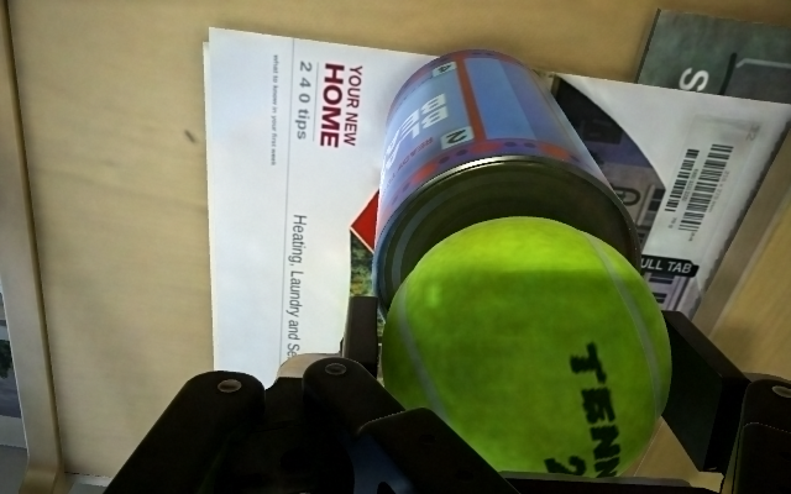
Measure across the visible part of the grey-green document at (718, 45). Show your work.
Real span ≈ 3.0 cm
Edges: (712, 93), (723, 17)
Apparent span = √((723 − 712)² + (93 − 17)²) = 77 px
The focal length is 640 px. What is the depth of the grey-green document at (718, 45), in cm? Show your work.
Distance from the camera = focal length × real span / apparent span = 640 × 3.0 / 77 = 24.9 cm
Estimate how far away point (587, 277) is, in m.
0.128
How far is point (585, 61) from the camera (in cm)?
26.2
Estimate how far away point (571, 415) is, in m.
0.121
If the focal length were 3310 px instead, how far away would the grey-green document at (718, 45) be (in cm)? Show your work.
Distance from the camera = focal length × real span / apparent span = 3310 × 3.0 / 77 = 129.0 cm
